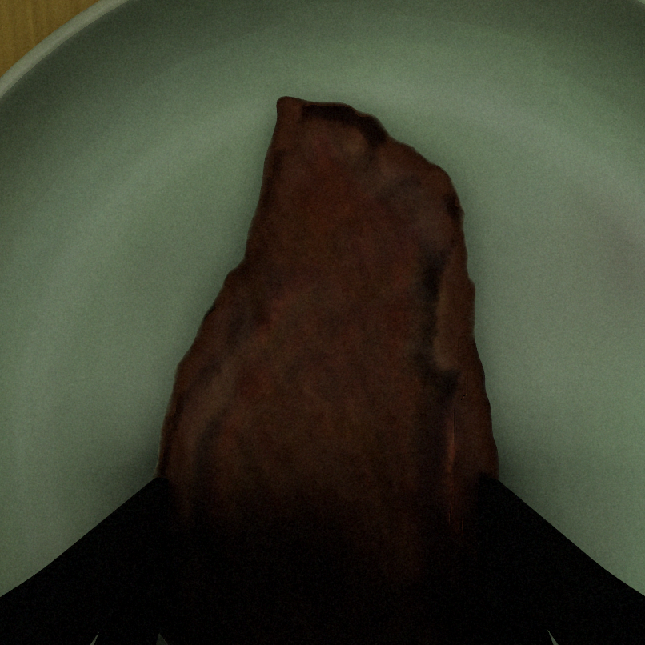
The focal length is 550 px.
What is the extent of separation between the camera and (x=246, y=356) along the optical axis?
0.349 feet

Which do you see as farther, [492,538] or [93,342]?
[93,342]

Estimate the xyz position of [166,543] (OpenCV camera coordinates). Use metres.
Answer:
(-0.029, 0.041, 0.103)

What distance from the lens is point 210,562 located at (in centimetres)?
10.5

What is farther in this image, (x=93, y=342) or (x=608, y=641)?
(x=93, y=342)

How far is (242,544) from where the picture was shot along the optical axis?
0.345ft

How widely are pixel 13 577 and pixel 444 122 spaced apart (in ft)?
0.480

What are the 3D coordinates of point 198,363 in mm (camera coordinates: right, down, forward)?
(-23, 8, 105)

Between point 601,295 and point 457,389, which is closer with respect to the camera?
point 457,389

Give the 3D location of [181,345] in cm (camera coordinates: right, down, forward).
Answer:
(-3.4, 0.5, 13.3)

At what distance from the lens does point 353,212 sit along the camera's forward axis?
106 millimetres

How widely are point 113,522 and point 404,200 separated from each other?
7.5 centimetres

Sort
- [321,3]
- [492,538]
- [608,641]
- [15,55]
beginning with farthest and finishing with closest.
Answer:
[15,55] > [321,3] > [492,538] > [608,641]

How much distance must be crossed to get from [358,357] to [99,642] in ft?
0.209

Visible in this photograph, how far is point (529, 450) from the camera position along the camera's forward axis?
0.429 ft

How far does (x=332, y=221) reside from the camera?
0.347 feet

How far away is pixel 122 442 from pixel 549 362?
104 mm

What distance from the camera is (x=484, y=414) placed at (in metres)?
0.108

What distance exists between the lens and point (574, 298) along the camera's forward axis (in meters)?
0.131

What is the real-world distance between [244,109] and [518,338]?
0.086 metres

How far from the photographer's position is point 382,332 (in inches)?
4.14

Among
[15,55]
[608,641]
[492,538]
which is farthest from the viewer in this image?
[15,55]

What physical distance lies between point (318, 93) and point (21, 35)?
0.260 ft
